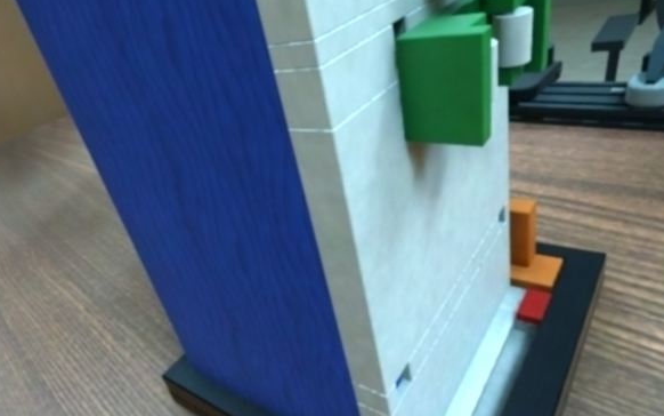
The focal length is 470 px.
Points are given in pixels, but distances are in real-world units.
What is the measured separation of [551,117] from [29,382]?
434 mm

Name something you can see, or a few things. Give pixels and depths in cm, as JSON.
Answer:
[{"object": "green bracket", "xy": [440, 87], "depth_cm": 11.3}, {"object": "blue box", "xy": [208, 138], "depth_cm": 12.2}]

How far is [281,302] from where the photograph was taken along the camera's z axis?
144 mm

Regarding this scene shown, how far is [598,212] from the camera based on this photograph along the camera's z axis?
307 mm

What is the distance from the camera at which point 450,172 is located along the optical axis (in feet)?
0.51

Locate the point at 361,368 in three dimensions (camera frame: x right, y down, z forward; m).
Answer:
(0.008, 0.047, 0.138)

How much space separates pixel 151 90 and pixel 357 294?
7.7cm

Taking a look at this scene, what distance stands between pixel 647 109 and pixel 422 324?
31.9 centimetres

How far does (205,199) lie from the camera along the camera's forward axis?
5.39 inches

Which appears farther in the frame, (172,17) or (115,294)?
(115,294)

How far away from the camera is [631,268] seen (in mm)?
261

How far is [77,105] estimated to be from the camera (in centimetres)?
15.0

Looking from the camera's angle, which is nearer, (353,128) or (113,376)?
(353,128)

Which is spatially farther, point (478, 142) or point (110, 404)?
point (110, 404)

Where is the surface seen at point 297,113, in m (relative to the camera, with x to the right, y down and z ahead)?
(-0.008, -0.020, 0.101)

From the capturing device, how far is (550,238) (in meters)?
0.29

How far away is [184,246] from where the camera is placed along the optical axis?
160mm

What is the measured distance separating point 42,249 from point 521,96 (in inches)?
17.68
